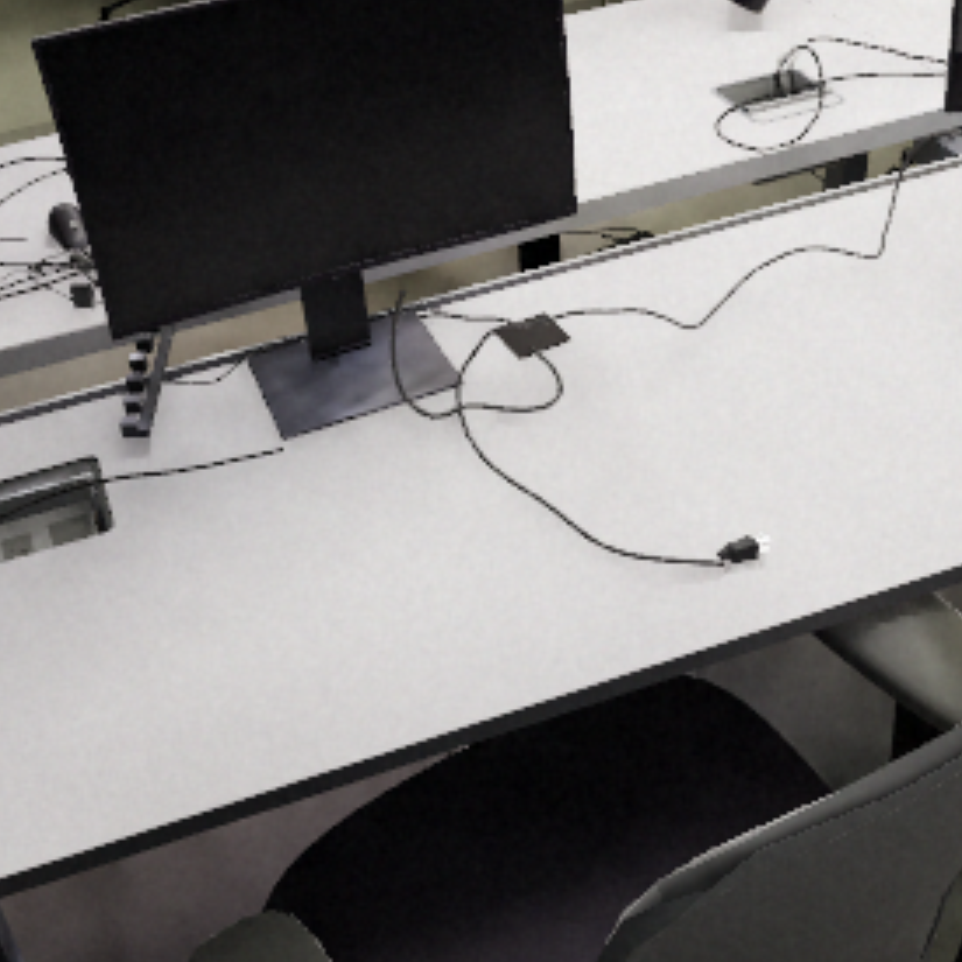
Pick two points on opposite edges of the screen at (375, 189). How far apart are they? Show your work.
True size ~ 56.8 cm
Endpoints: (91, 253), (573, 146)
Apparent size = sqrt((573 - 91)**2 + (253 - 146)**2) = 494 px
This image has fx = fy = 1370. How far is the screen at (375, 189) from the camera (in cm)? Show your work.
Distance = focal length * true size / apparent size = 1370 * 56.8 / 494 = 157.5 cm
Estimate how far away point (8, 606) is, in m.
1.421
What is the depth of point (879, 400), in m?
1.537
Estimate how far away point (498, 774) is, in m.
1.481
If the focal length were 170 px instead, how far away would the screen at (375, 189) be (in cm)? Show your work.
Distance = focal length * true size / apparent size = 170 * 56.8 / 494 = 19.5 cm
